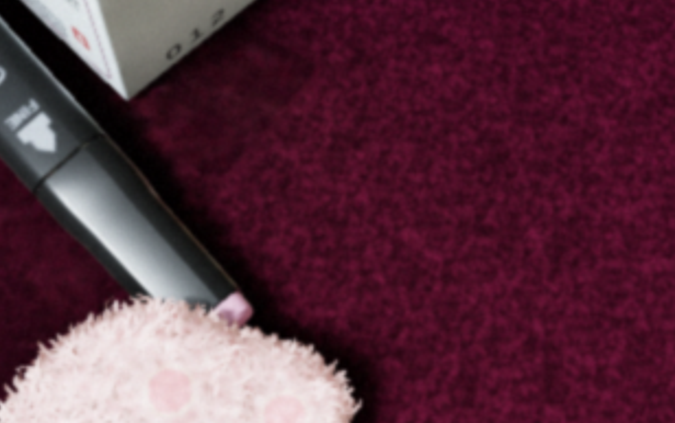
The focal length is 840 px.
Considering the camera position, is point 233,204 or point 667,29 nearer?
point 233,204

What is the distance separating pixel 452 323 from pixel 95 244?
0.062 m

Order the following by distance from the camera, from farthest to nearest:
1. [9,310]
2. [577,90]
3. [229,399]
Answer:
1. [577,90]
2. [9,310]
3. [229,399]

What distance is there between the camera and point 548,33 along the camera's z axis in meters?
0.172

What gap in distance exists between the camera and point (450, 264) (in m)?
0.152

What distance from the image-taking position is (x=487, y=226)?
0.155 meters

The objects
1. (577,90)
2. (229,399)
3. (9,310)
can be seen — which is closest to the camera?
(229,399)

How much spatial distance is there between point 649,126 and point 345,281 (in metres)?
0.069

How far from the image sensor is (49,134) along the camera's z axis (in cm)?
13.4

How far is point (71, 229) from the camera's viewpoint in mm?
133

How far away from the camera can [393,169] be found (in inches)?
6.23

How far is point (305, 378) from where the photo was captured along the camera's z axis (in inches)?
4.79

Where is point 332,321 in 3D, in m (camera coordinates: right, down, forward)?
(-0.001, 0.019, 0.146)

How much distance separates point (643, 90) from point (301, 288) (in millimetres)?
80

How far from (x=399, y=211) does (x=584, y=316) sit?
0.038m

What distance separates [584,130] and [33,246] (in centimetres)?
10.5

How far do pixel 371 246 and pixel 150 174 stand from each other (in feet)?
0.139

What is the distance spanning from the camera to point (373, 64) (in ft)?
0.546

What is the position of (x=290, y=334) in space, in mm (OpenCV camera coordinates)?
(-8, 21, 145)

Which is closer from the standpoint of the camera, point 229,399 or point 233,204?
point 229,399

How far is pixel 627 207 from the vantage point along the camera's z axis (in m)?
0.159

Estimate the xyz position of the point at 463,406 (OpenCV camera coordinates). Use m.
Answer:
(0.021, 0.033, 0.143)
